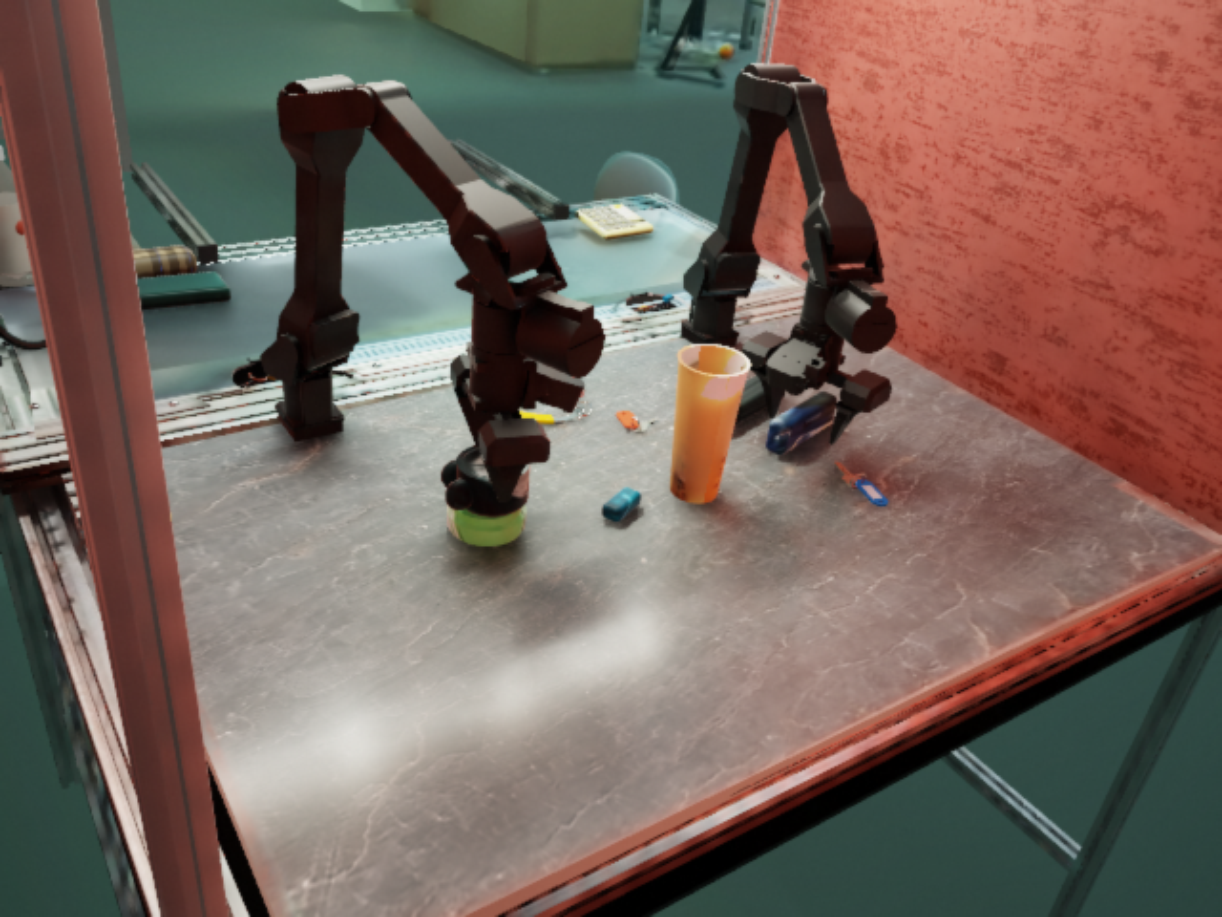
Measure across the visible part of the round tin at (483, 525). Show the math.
Real size ≈ 8.1 cm
Edges: (447, 525), (525, 526)
Apparent size = √((525 − 447)² + (526 − 525)²) = 78 px
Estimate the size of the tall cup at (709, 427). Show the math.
Real size ≈ 17.9 cm
Edges: (704, 502), (715, 344)
Apparent size = √((715 − 704)² + (502 − 344)²) = 158 px
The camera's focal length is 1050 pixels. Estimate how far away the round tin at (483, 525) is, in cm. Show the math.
Depth = focal length × real size / apparent size = 1050 × 8.1 / 78 = 109.0 cm
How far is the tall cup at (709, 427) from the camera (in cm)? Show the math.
Depth = focal length × real size / apparent size = 1050 × 17.9 / 158 = 119.0 cm
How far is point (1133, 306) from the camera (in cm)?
133.3
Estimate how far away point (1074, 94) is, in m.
1.337
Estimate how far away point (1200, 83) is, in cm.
120.8
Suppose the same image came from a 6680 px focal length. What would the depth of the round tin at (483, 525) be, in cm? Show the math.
Depth = focal length × real size / apparent size = 6680 × 8.1 / 78 = 693.7 cm
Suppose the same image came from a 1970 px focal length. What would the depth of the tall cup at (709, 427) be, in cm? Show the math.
Depth = focal length × real size / apparent size = 1970 × 17.9 / 158 = 223.2 cm
